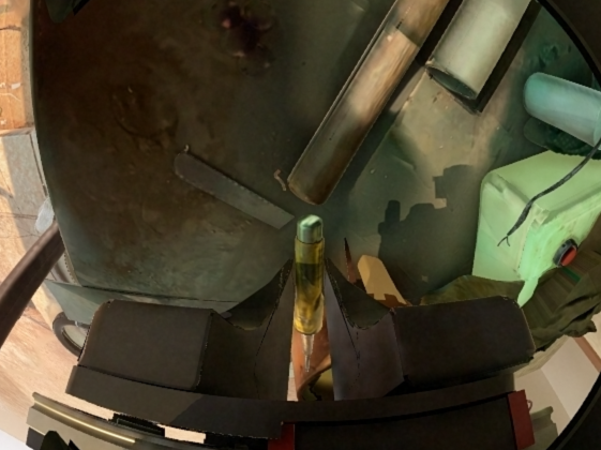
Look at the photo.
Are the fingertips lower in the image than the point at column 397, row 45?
yes
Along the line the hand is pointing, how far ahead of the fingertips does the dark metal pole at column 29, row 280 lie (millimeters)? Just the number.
22
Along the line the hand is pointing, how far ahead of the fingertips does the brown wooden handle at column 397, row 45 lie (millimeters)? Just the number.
118
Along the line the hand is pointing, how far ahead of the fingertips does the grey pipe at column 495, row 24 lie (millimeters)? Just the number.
120
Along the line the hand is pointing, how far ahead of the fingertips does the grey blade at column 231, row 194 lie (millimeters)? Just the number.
103
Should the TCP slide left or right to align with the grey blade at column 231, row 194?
left
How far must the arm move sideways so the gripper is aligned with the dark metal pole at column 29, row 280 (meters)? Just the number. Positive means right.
-0.318
